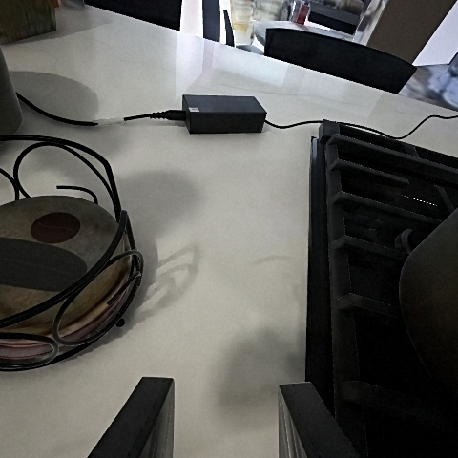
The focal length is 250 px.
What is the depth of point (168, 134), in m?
0.329
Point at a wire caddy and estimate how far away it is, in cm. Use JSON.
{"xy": [96, 269], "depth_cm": 10.9}
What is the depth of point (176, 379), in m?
0.158
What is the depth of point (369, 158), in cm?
35.9
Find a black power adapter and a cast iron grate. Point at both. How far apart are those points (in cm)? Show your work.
Black power adapter: pixel (233, 112), depth ≈ 33.3 cm
Cast iron grate: pixel (367, 398), depth ≈ 14.1 cm
Gap across the image ≈ 25.8 cm
Depth gap = 33.3 - 14.1 = 19.2 cm
Straight-line distance = sqrt(gap across the image^2 + depth gap^2) = sqrt(25.8^2 + 19.2^2) = 32.2 cm
